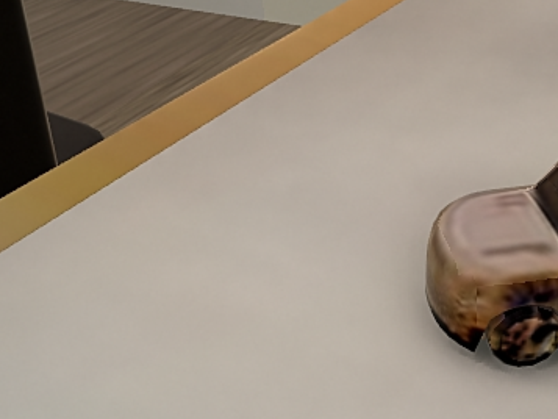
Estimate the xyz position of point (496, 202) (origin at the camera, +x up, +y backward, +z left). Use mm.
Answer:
(1, -144, -36)

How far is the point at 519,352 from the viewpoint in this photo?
0.436 feet

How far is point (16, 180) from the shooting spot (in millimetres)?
434

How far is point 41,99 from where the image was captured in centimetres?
43.6

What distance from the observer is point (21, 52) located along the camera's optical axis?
0.415 metres

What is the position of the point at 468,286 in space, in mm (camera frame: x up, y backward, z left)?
(-11, -131, -28)

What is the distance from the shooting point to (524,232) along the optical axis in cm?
13.5

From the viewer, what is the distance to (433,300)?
0.142m

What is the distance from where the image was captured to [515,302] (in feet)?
0.421

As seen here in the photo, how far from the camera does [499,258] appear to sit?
0.432 feet

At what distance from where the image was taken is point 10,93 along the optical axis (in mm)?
416
